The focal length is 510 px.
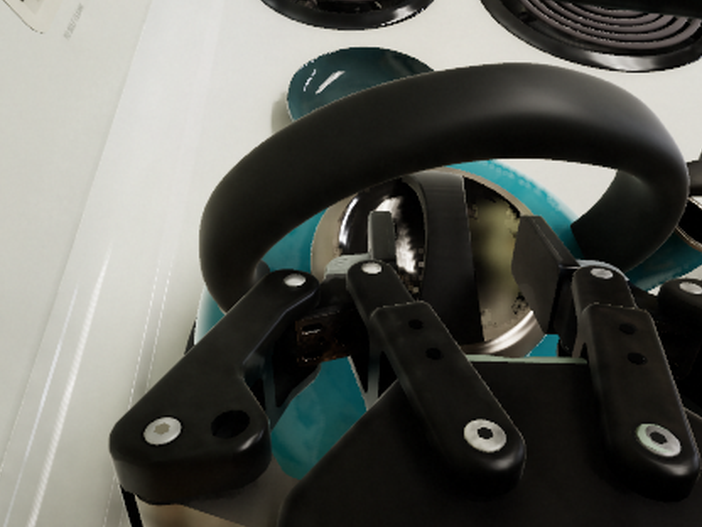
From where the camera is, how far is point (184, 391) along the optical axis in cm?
8.5

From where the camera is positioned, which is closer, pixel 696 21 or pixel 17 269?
pixel 17 269

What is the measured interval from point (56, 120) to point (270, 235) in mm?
119

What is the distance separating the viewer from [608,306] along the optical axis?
102 mm

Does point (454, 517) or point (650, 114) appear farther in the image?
point (650, 114)

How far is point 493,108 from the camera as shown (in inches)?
4.58

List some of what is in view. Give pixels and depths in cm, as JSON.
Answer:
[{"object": "teal kettle", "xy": [365, 152], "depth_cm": 11.9}]

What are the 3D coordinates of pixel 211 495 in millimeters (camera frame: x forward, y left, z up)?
(79, 21, -35)

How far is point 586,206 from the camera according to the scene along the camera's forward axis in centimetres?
36.3

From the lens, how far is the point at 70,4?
0.213 metres

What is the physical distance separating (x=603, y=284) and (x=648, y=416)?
0.047m

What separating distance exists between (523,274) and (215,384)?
0.107 meters

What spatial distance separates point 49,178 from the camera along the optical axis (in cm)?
18.8

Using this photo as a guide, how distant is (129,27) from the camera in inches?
9.81

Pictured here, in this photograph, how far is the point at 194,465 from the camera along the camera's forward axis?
7.4 cm

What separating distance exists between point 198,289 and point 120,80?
0.132 metres

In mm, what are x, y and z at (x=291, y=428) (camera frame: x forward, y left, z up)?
(175, 20, -56)

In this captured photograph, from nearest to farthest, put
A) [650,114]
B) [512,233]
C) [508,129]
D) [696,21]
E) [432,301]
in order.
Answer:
1. [508,129]
2. [650,114]
3. [432,301]
4. [512,233]
5. [696,21]
